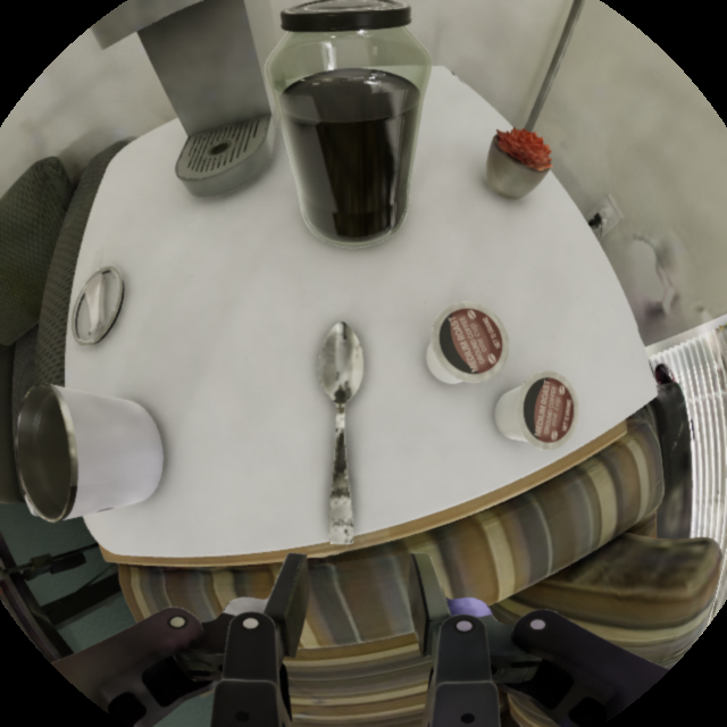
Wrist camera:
[INFO] real distance the silver spoon near (344, 350) to the spot at (479, 327): 94 mm
[INFO] the spot at (161, 415) depth beyond the white mug near (86, 433): 84 mm
[INFO] distance between the potted succulent near (516, 177) and the dark jar near (362, 172): 159 mm
[INFO] more distant of the coffee pod near (482, 339) / the silver spoon near (344, 350): the silver spoon
[INFO] est. distance the spot at (249, 344) to the white mug near (86, 433): 134 mm
[INFO] the dark jar near (362, 172)-the potted succulent near (516, 177) closer to camera: the dark jar
[INFO] the spot at (131, 293) range from camera: 227 mm
